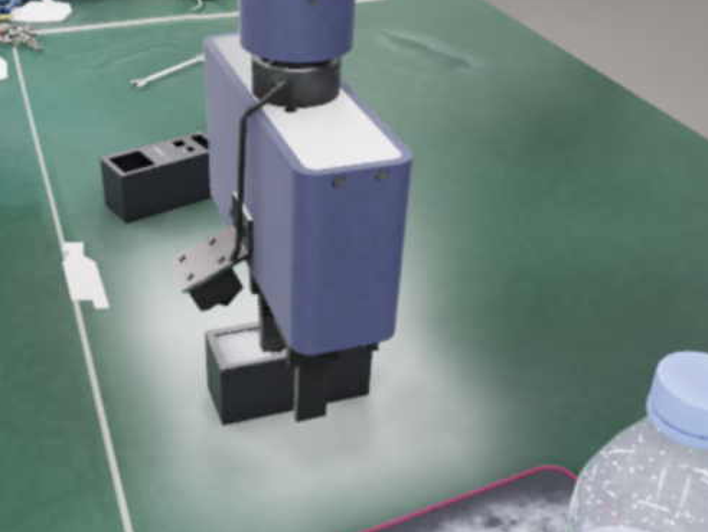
depth gap the dark grey enclosure at x=178, y=167 vs the spot at pixel x=61, y=420 - 20.3 centimeters
measured distance the dark grey enclosure at x=178, y=167 to the spot at pixel x=561, y=144 - 38.4 centimeters
depth of the spot at pixel x=342, y=322 - 36.6 centimeters
foreground pick, the spot at pixel x=403, y=366 vs the spot at pixel x=561, y=144 - The spot at pixel x=403, y=366
closer: the spot at pixel x=609, y=289 or the clear water bottle at x=653, y=503 - The clear water bottle at x=653, y=503
the clear water bottle at x=653, y=503–the spot at pixel x=672, y=332 distance - 37.2 centimeters
the spot at pixel x=46, y=382 depth from viewpoint - 57.1 centimeters
